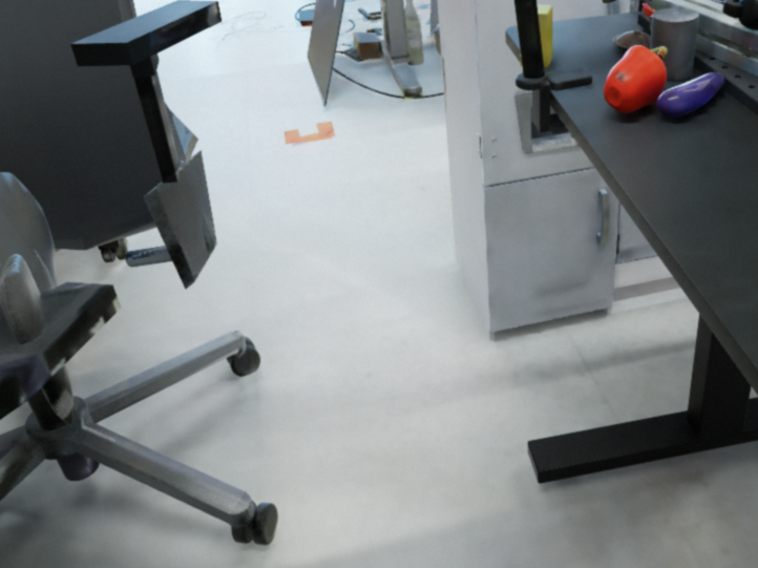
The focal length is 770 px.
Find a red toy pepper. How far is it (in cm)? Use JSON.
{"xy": [643, 66], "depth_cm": 69.0}
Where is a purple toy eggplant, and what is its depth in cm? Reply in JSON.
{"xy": [674, 103], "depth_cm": 68.3}
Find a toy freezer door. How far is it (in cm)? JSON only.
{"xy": [531, 243], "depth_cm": 140.5}
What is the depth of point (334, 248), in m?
1.824
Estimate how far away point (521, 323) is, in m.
1.494
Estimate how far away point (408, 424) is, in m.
1.337
